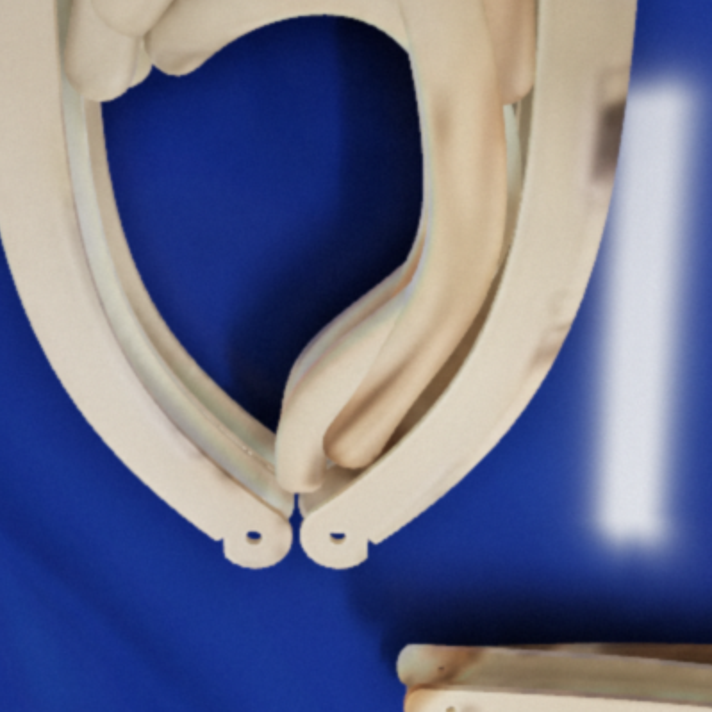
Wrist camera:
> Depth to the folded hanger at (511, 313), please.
The folded hanger at (511, 313) lies at roughly 106 mm from the camera.
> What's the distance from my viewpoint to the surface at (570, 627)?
The surface at (570, 627) lies at roughly 154 mm from the camera.
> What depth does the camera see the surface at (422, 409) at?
Along the camera's viewing axis, the surface at (422, 409) is 120 mm out.
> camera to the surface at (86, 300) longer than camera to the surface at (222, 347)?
No
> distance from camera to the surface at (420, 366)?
From where the picture was taken, the surface at (420, 366) is about 111 mm away.
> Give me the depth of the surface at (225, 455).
The camera's distance to the surface at (225, 455) comes out to 122 mm.
